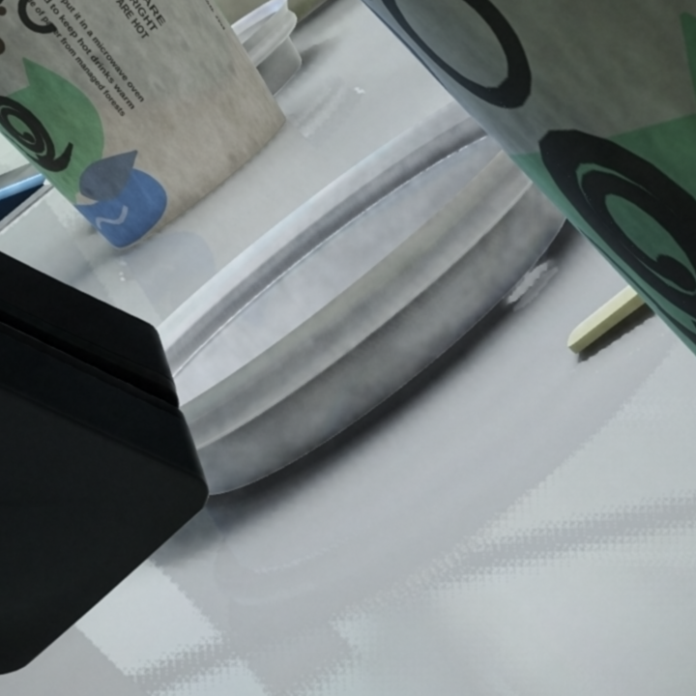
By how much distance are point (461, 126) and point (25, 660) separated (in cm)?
29.5

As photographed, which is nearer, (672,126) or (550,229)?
(672,126)

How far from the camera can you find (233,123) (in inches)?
29.34

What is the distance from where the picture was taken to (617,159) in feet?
0.68

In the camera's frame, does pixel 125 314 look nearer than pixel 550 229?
Yes

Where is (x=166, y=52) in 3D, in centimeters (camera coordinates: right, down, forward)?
(-4.7, -7.6, 73.6)

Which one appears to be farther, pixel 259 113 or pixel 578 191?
pixel 259 113

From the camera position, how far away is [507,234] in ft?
1.38

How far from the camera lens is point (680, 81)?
0.649ft

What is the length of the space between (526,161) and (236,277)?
27.3 centimetres

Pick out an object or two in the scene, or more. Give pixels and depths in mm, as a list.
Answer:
- cream utensil (606, 317): 367 mm

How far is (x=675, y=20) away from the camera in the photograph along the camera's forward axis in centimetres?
19.5

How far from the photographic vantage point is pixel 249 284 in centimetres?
49.0

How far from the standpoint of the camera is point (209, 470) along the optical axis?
1.412 feet

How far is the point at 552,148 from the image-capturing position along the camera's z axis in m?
0.21

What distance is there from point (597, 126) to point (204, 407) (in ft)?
0.70

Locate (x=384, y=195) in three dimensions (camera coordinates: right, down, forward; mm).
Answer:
(6, -26, 489)
